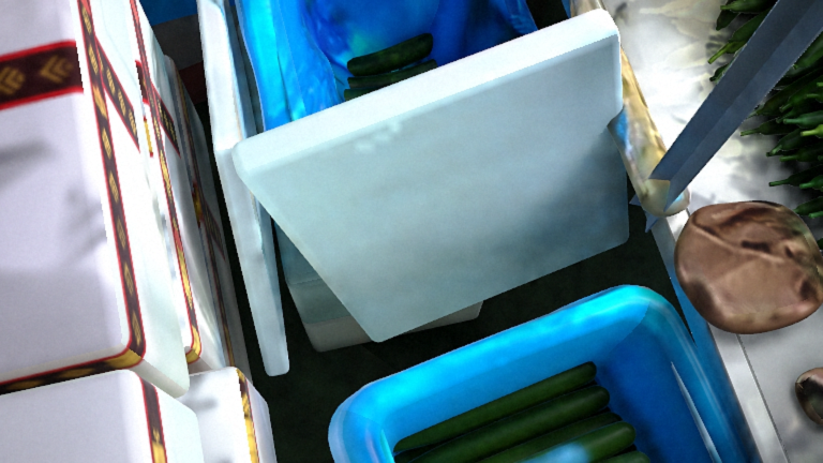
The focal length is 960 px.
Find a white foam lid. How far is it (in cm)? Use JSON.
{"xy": [496, 175], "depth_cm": 99.6}
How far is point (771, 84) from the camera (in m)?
0.668
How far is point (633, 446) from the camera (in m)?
1.028
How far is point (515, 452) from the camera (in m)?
1.020
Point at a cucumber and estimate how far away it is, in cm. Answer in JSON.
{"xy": [385, 59], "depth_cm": 132.2}
